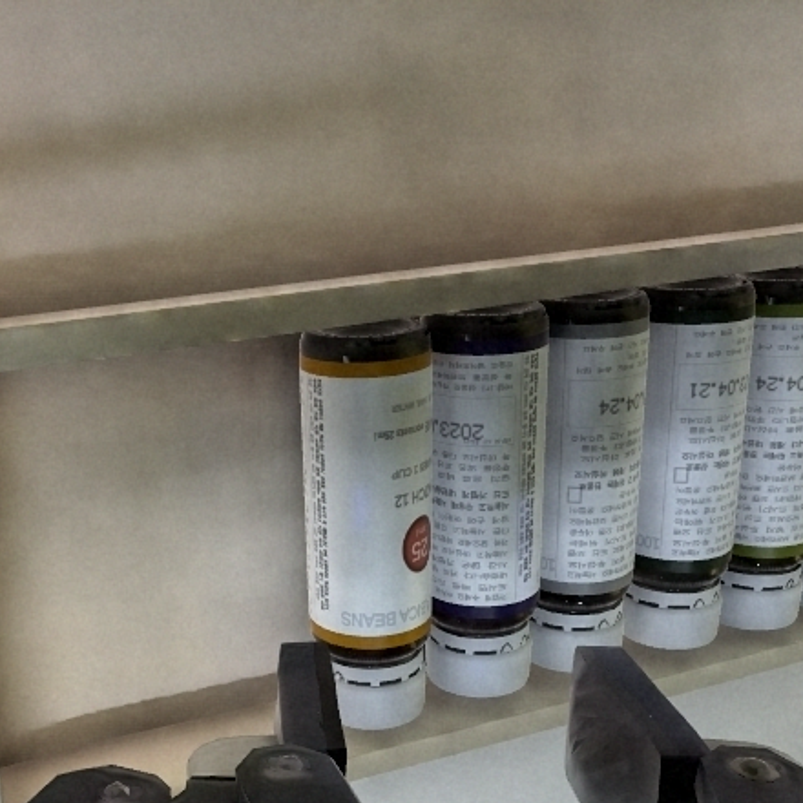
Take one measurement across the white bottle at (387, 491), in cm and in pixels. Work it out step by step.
Actual size: about 2.4 cm
Edges: (304, 491), (432, 491)
Apparent size = 432 - 304 = 128 px
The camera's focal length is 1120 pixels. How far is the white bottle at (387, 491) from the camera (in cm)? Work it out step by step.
Distance from the camera = focal length * actual size / apparent size = 1120 * 2.4 / 128 = 21.0 cm
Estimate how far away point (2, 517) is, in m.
0.203
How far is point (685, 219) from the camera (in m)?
0.239
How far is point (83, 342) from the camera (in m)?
0.175
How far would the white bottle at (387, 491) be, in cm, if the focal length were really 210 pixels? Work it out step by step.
Distance from the camera = focal length * actual size / apparent size = 210 * 2.4 / 128 = 3.9 cm
